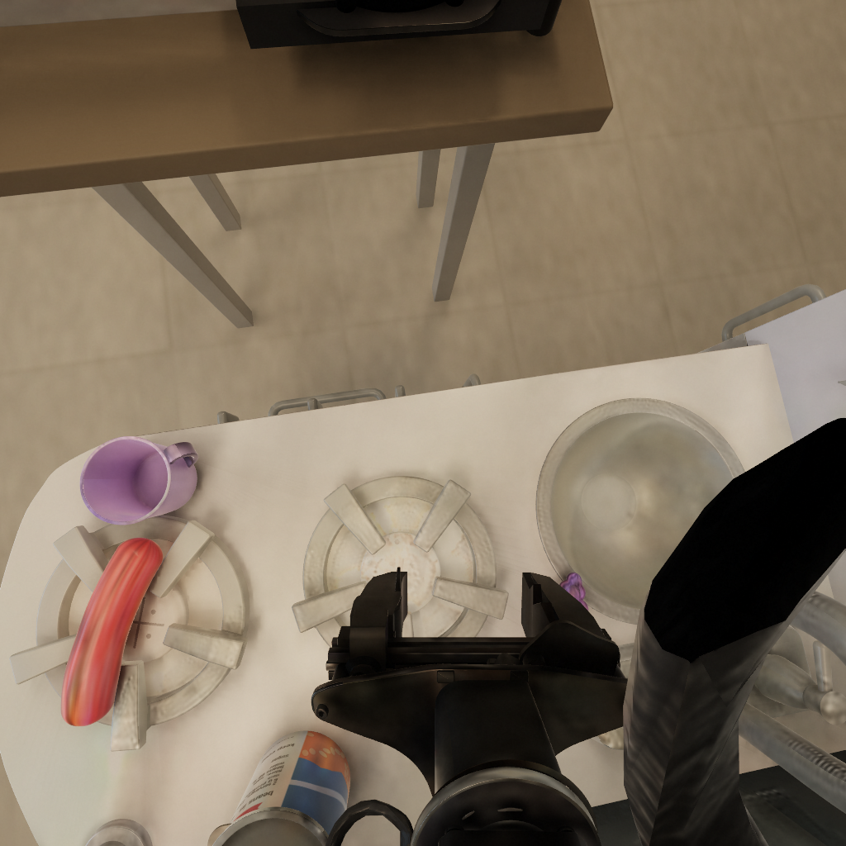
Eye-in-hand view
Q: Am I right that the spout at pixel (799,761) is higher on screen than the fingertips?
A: No.
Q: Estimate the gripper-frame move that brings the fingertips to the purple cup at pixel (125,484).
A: Left 0.215 m, then up 0.023 m, then forward 0.106 m.
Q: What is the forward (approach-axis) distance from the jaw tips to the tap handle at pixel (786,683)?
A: 0.071 m.
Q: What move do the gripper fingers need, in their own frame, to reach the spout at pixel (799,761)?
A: Right 0.163 m, then down 0.088 m, then forward 0.008 m.
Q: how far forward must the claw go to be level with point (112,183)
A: 0.081 m.
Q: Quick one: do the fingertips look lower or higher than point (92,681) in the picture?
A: Higher.
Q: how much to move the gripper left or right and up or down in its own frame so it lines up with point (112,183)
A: Left 0.192 m, then up 0.203 m.
